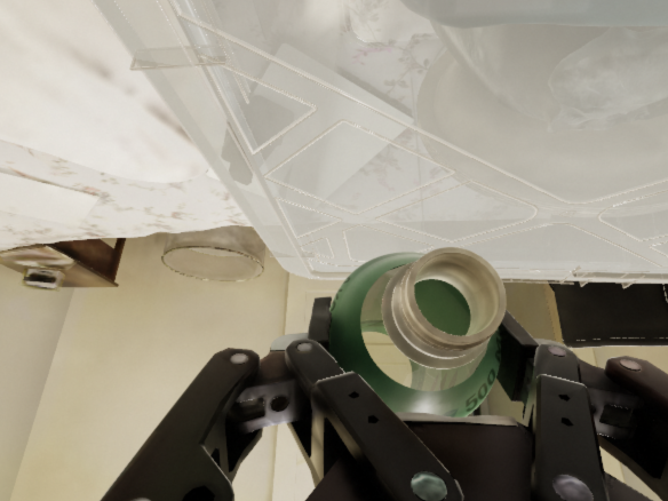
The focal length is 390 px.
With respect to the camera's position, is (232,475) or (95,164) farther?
(95,164)

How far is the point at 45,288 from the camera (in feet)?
5.293

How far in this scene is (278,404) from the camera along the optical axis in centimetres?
11.7

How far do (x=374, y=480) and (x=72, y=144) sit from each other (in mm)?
358

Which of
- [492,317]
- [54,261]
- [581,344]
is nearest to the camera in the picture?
[492,317]

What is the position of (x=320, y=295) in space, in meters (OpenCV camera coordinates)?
(-0.065, 0.231, 2.004)

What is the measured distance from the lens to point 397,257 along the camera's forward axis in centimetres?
14.5

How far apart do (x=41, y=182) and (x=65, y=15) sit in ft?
1.858

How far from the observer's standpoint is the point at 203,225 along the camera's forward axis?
83.4cm

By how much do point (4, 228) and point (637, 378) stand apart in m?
1.089

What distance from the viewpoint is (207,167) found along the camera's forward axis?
40.4cm

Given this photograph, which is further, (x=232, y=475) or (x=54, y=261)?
(x=54, y=261)

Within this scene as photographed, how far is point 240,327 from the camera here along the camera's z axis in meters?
2.038

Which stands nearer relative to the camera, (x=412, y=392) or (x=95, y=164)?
(x=412, y=392)

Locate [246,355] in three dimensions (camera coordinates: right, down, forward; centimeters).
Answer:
(-2.5, 3.0, 11.4)

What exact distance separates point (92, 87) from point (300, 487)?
1.784 metres

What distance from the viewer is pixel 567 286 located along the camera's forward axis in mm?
440

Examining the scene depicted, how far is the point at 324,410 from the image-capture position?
9.2 centimetres

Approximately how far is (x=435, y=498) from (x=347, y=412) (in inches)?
0.99

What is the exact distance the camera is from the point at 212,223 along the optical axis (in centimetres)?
82.4

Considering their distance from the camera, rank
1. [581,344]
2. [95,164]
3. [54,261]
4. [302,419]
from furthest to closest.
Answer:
1. [54,261]
2. [581,344]
3. [95,164]
4. [302,419]

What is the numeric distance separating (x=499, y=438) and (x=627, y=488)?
2.4 centimetres

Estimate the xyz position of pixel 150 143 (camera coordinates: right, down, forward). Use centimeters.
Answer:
(-15.7, -9.2, 34.1)
